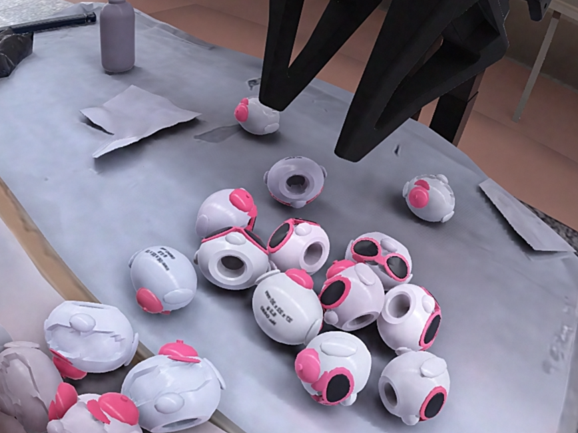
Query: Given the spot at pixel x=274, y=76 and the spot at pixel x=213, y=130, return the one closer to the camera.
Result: spot at pixel x=274, y=76
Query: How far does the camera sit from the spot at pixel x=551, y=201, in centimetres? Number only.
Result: 156.7
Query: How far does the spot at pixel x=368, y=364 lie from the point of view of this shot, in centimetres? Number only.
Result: 12.2
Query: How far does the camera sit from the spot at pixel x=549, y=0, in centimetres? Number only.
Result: 12.9
